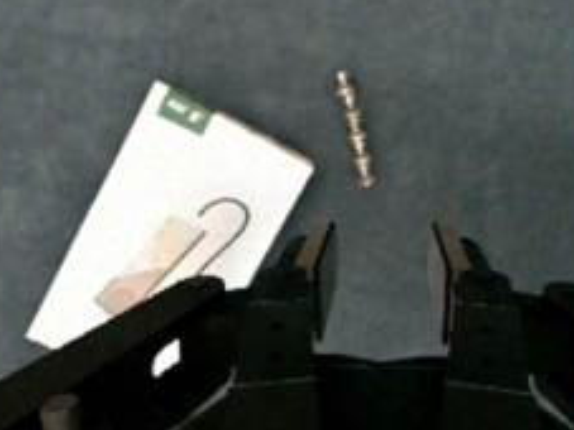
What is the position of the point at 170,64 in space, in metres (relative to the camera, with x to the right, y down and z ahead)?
(-0.072, -0.099, 0.326)

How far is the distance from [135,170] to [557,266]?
12.14 inches

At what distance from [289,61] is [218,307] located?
242 millimetres

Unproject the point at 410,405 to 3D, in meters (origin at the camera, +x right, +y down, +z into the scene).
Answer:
(0.020, 0.029, 0.073)

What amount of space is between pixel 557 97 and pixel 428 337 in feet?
0.67

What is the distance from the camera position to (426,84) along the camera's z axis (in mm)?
317

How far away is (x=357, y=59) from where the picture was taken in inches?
12.45

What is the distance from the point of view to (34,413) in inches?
3.19

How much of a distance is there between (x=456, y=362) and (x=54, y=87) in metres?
0.33

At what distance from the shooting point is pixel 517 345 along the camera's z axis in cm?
7.5

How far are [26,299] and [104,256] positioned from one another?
8.0 cm

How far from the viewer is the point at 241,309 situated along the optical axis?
0.11 m

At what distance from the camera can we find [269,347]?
8.1 cm

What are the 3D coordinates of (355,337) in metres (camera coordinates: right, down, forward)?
(0.055, 0.092, 0.365)

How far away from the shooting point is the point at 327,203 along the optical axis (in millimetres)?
341

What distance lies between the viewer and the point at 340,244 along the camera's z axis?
0.35 metres

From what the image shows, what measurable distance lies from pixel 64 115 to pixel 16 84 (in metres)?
0.03

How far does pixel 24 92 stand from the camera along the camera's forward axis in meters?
0.34
